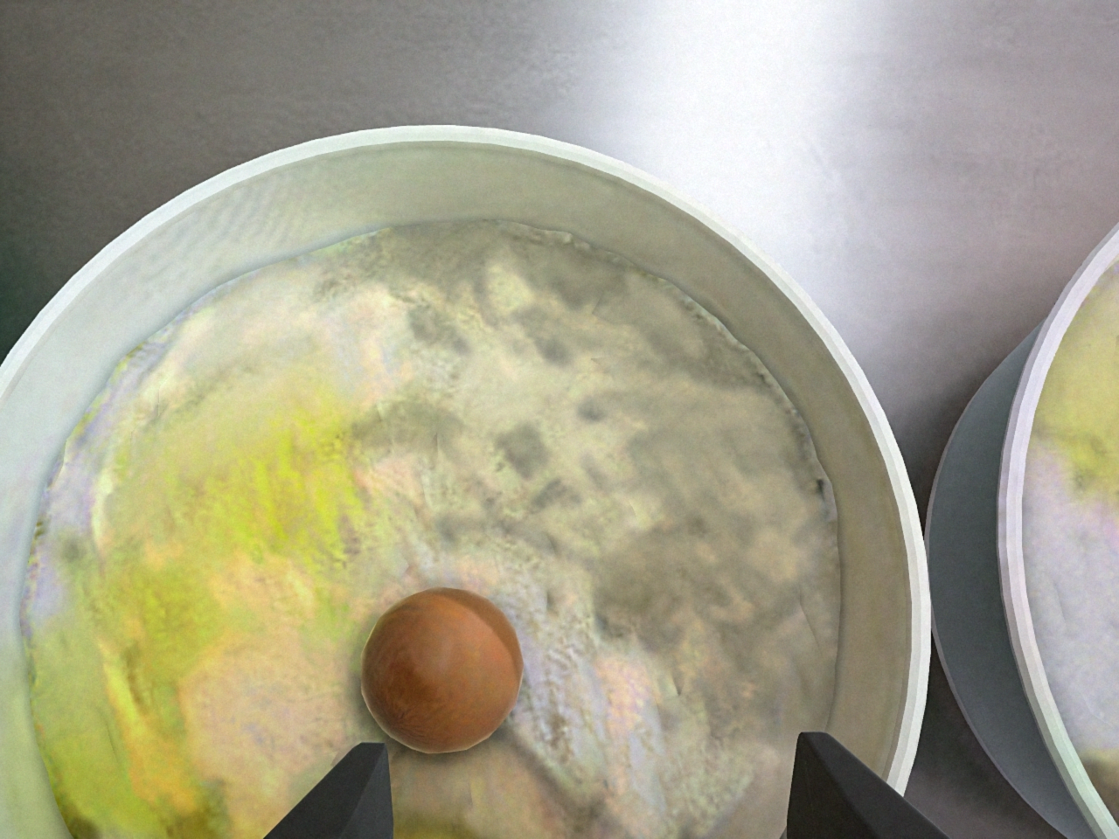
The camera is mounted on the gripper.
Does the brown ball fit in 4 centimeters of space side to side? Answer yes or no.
yes
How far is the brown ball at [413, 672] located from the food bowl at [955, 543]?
about 11.4 centimeters
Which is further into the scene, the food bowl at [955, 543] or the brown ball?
the food bowl
